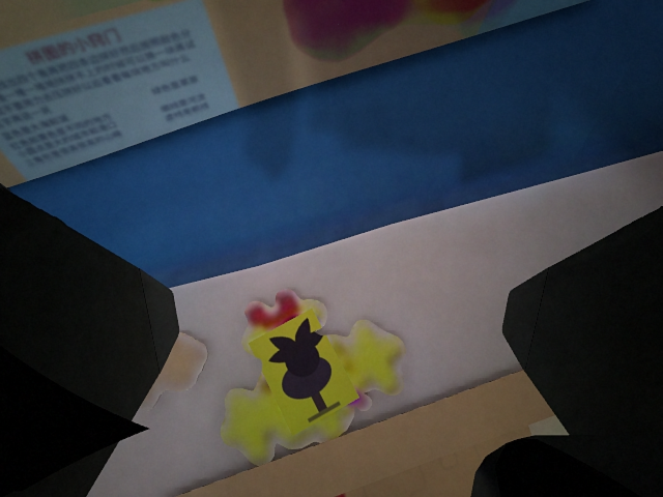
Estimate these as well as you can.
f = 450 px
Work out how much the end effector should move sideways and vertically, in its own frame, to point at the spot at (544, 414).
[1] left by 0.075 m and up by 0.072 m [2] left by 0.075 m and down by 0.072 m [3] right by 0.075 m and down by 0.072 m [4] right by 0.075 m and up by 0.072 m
[3] right by 0.075 m and down by 0.072 m
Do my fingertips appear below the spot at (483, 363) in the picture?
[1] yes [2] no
[2] no
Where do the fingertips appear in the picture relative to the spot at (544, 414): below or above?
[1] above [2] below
[1] above
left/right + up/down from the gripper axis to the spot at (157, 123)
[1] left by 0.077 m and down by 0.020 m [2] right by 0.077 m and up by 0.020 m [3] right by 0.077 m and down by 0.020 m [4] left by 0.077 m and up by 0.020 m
[4] left by 0.077 m and up by 0.020 m
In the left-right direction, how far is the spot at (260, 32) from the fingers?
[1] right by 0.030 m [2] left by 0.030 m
[2] left by 0.030 m
